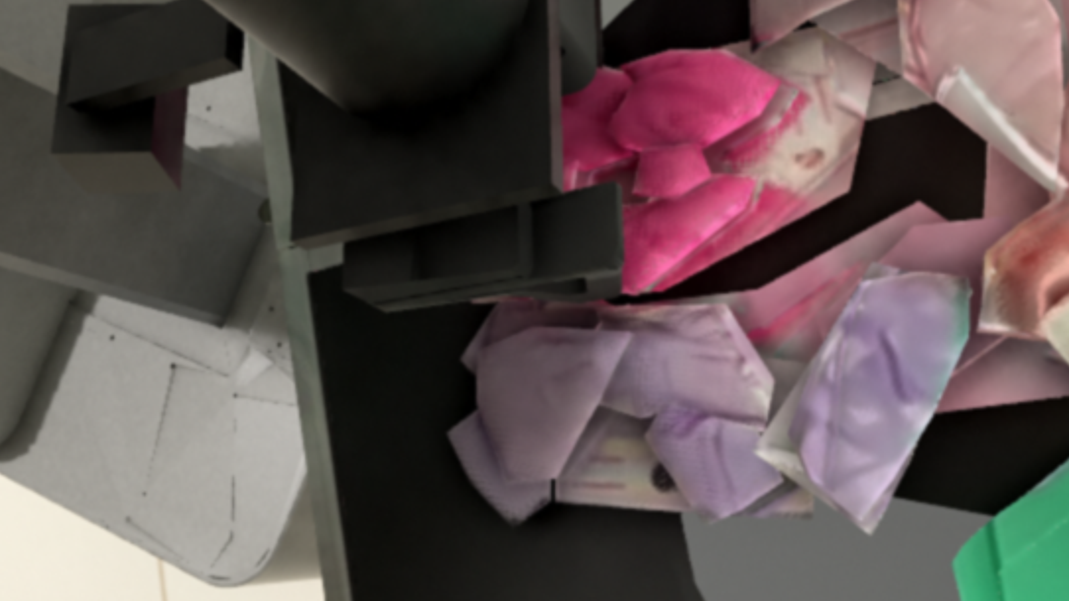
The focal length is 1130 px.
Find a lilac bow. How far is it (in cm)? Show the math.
Pixel: (873, 371)
Endpoints: (811, 492), (951, 274)
Size in pixels = sqrt((951 - 811)^2 + (492 - 274)^2) = 259 px
True size ≈ 6.7 cm
Depth = focal length * true size / size in pixels = 1130 * 6.7 / 259 = 29.2 cm
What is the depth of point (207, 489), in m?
0.901
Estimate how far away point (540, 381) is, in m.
0.330
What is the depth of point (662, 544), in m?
0.339
